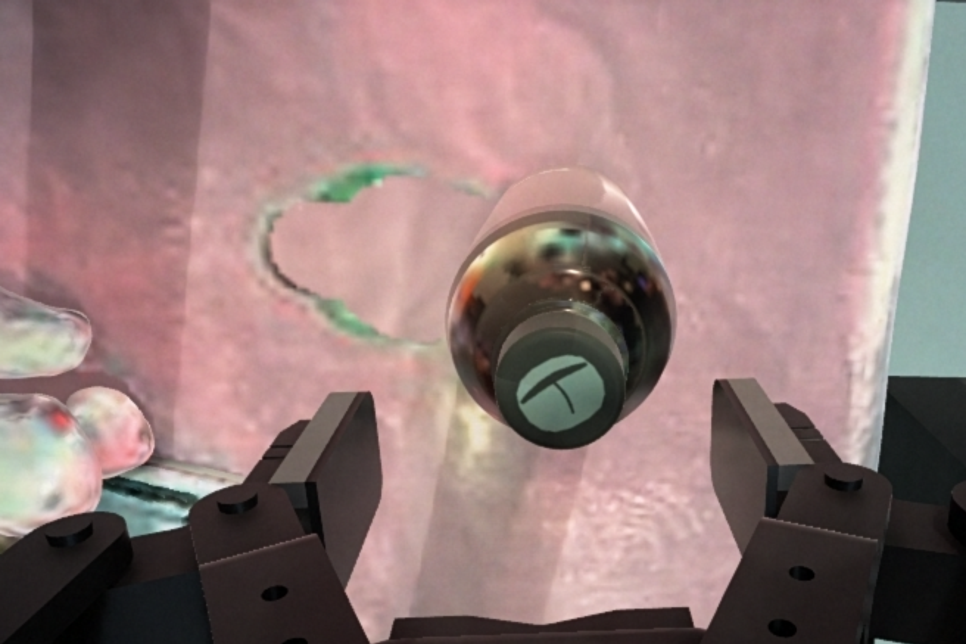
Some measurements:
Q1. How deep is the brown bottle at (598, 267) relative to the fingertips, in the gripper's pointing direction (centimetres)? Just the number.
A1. 5.7

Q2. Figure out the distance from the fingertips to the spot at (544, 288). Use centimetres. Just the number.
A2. 5.4

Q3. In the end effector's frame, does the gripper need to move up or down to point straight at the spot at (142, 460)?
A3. down

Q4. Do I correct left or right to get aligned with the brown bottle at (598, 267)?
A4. right

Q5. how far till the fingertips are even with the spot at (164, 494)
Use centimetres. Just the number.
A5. 20.9

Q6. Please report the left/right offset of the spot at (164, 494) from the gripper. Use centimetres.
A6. left by 17.9

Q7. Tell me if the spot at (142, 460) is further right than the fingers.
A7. No.

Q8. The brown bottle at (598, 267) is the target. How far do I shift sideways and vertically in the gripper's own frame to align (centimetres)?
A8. right by 1.3, up by 1.8

